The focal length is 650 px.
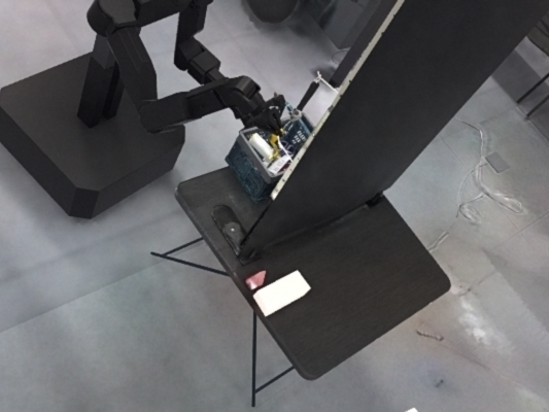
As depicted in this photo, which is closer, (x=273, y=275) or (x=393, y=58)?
(x=393, y=58)

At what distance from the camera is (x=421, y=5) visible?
1.29 m

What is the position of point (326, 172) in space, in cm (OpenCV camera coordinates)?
(14.3, -9.3, 180.1)

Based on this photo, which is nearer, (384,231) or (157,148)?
(384,231)

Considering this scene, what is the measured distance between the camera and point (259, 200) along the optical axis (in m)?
2.19

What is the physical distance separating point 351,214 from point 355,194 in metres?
0.17

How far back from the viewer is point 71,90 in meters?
2.78

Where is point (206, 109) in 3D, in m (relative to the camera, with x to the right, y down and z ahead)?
(-0.203, -0.288, 1.947)

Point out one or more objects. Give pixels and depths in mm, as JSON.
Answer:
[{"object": "yellow handled paint roller", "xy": [261, 147], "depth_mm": 2006}, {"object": "white box", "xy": [293, 286], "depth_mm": 2007}]

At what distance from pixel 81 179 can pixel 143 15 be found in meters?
0.76

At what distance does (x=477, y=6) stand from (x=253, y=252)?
97.9 cm

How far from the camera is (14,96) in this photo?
2.65m

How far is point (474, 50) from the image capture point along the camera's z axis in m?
1.68

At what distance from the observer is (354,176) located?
2.00 m

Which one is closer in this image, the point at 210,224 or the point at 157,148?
the point at 210,224

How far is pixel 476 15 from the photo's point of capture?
4.875 ft

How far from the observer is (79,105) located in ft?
8.74

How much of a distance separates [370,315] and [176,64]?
1271 mm
